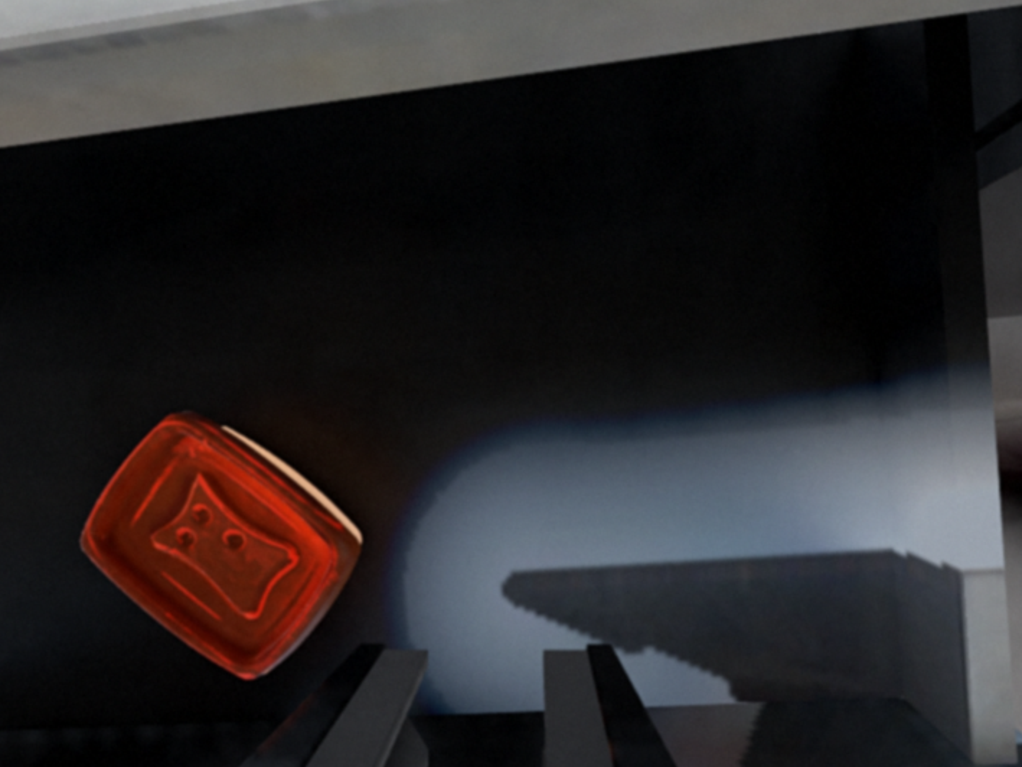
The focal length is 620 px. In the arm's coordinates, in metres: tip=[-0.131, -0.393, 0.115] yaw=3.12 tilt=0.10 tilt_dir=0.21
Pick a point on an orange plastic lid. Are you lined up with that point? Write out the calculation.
Orange plastic lid: at (232, 577)
Where the gripper would land: (555, 518)
Offset right in the picture ≈ -0.141 m
Offset up in the picture ≈ -0.022 m
Picture right, in the arm's axes = (cos(yaw), sin(yaw)) = (cos(3.12), sin(3.12)) = (-1.000, 0.022)
Picture up, in the arm's axes = (-sin(yaw), cos(yaw)) = (-0.022, -1.000)
Move = offset right · picture right + offset up · picture up = -0.141 · (-1.000, 0.022) + (-0.022) · (-0.022, -1.000) = (0.141, 0.019) m
New position = tip + move = (-0.131, -0.393) + (0.141, 0.019) = (0.010, -0.374) m
Distance to move = √(0.141² + 0.019²) = 0.142 m
Lined up (within 0.02 m)? 0.142 ≥ 0.02, so no
